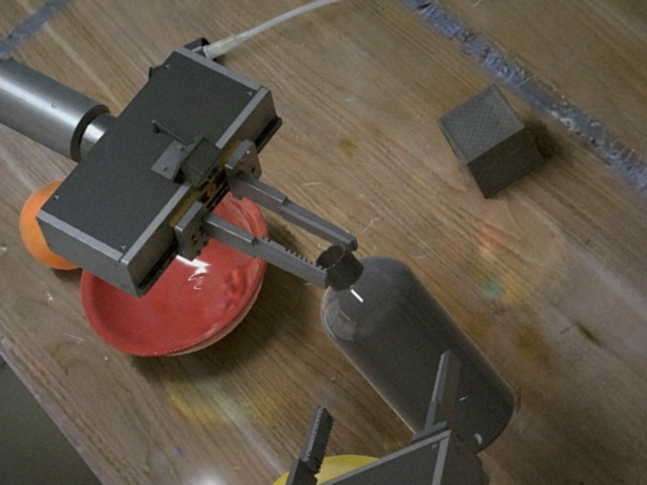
Of the two, the dark grey block at (490, 133) and point (142, 255), which one is farther back? dark grey block at (490, 133)
Tell me the distance from the viewpoint to point (223, 87). (Unit: centimeters) 142
Does point (149, 204) appear closer to the camera than point (245, 29) in this picture? True or false? True.
From the camera's point of view, is point (531, 51) more than 330 centimeters away? True or false? False.
